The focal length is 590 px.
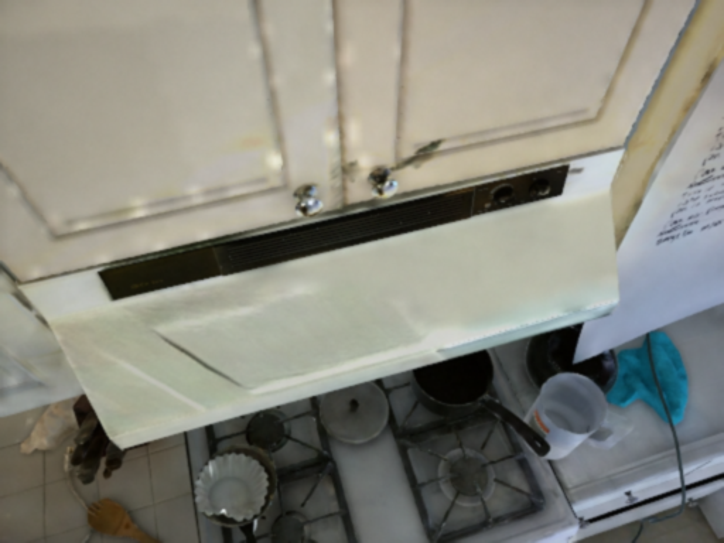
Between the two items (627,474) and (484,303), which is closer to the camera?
(484,303)

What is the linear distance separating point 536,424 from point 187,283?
0.805 meters

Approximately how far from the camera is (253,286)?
73.7cm

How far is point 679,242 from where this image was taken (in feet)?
3.316

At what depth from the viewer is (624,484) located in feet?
4.137

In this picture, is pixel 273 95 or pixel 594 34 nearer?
pixel 273 95

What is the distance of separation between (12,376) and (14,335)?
0.353ft

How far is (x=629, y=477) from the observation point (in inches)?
49.92

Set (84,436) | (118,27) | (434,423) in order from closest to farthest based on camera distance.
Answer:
1. (118,27)
2. (84,436)
3. (434,423)

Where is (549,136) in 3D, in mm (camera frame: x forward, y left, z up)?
(705, -225, 162)

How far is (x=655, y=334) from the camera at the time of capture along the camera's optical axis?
144.5 cm

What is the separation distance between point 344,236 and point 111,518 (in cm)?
90.2

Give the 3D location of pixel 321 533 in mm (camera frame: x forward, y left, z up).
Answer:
(1248, 86, -558)

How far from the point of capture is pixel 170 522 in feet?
4.038

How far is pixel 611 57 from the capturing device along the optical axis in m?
0.623

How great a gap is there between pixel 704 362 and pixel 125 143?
4.606 ft

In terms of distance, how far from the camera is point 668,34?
618 mm
